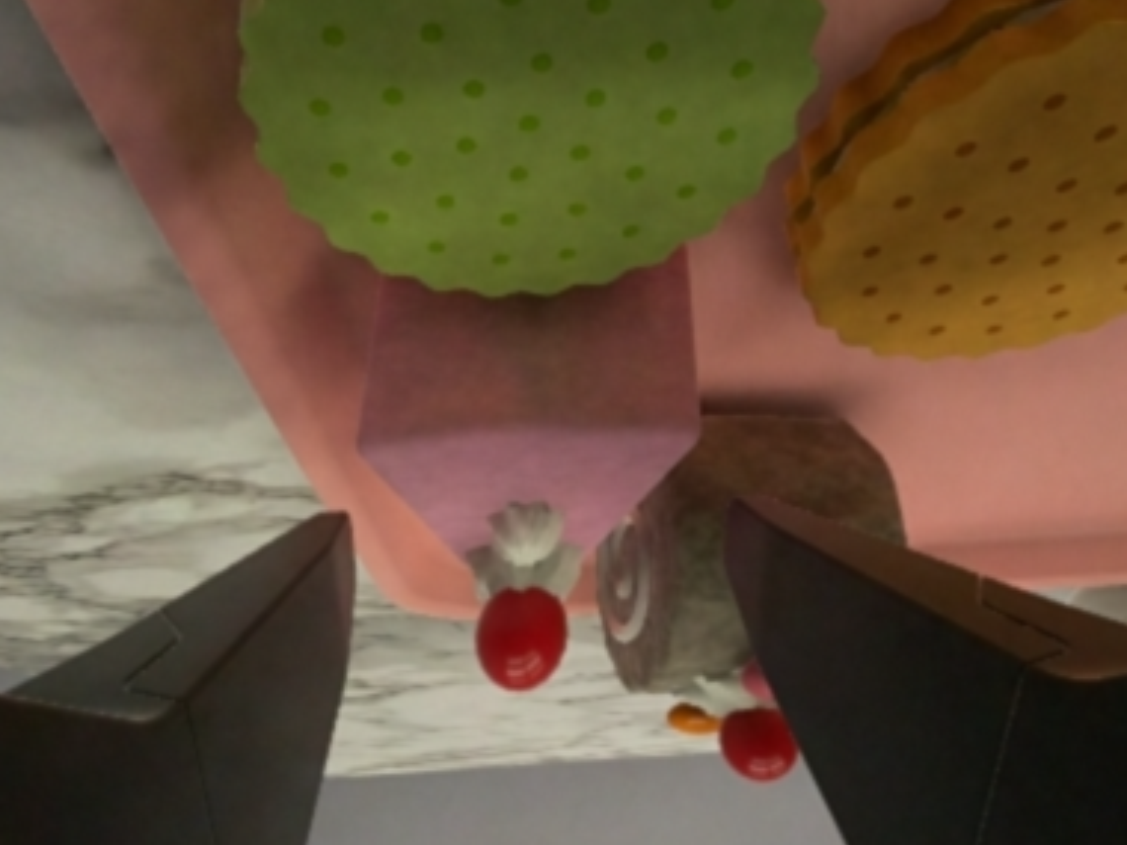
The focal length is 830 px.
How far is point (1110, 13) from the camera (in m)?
0.07
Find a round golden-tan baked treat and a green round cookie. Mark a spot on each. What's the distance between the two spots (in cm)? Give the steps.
Round golden-tan baked treat: pixel (1048, 117), depth: about 7.4 cm
Green round cookie: pixel (627, 75), depth: about 6.6 cm
Gap across the image: about 3.9 cm
Depth gap = 7.4 - 6.6 = 0.8 cm
Straight-line distance = sqrt(gap across the image^2 + depth gap^2) = sqrt(3.9^2 + 0.8^2) = 4.0 cm
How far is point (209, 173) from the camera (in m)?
0.08
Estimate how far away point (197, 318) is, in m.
0.12
